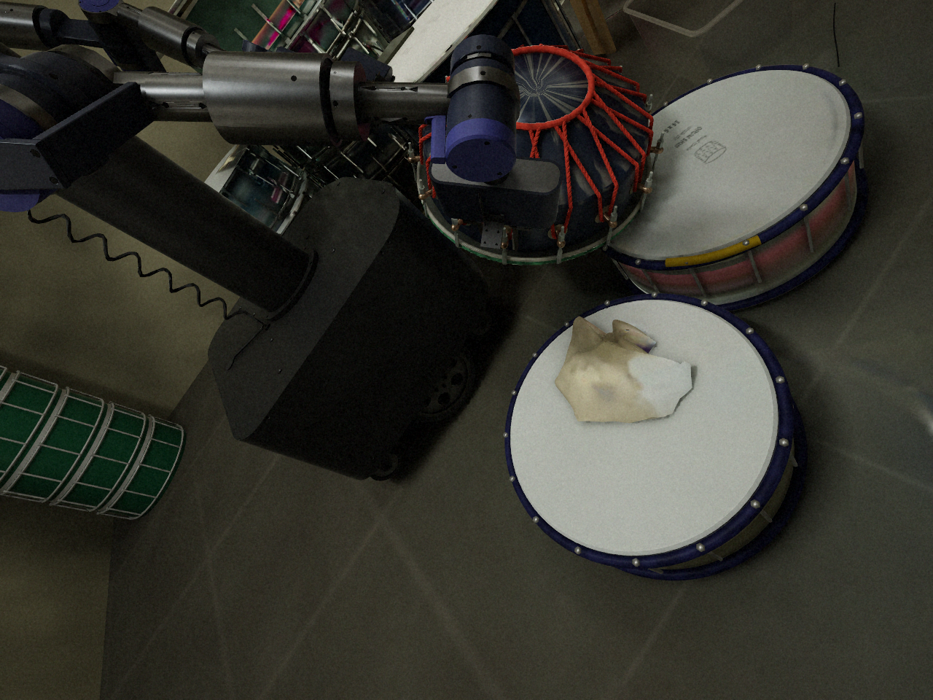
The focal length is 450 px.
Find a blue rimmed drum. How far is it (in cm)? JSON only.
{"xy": [613, 482], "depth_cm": 61.2}
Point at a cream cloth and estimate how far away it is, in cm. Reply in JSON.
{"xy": [636, 391], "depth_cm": 62.3}
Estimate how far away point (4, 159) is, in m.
0.298
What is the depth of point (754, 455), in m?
0.522
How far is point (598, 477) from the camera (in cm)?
62.8
